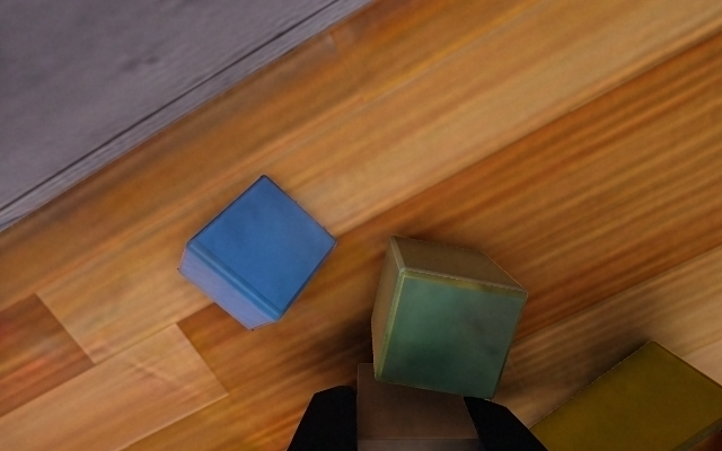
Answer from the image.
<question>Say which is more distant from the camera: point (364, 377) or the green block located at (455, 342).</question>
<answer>point (364, 377)</answer>
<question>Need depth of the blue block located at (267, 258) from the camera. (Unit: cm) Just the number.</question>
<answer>9.1</answer>
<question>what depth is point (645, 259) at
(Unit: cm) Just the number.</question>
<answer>10.6</answer>
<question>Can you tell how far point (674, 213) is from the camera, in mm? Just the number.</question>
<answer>103</answer>
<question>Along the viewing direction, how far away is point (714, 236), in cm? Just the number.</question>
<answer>10.5</answer>
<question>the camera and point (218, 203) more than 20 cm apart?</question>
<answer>No.</answer>
